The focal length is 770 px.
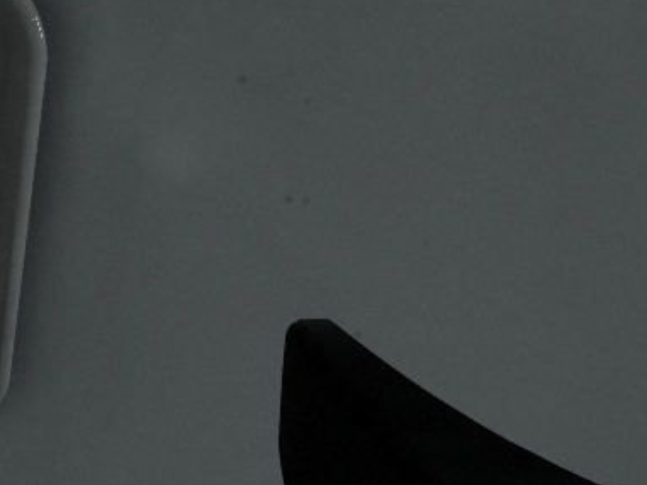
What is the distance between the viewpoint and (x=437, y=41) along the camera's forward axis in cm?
22.2

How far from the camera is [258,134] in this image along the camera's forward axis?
0.763ft

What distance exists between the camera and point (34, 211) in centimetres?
24.0

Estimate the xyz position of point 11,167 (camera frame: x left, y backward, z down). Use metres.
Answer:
(0.095, -0.219, -0.023)

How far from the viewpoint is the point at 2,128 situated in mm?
216

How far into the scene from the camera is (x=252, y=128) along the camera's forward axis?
0.758ft

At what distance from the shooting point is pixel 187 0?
20.5 cm

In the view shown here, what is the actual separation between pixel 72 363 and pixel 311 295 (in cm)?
9.5

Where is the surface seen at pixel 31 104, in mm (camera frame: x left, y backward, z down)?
(83, -205, -39)

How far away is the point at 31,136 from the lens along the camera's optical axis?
0.691ft

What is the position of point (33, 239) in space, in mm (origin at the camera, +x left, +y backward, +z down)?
(99, -247, -1)

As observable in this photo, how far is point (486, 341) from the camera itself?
0.292 metres

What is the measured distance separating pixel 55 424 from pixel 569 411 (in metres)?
0.195

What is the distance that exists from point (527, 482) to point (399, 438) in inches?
0.43

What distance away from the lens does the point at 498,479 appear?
0.067 m

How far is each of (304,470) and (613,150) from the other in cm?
18.2
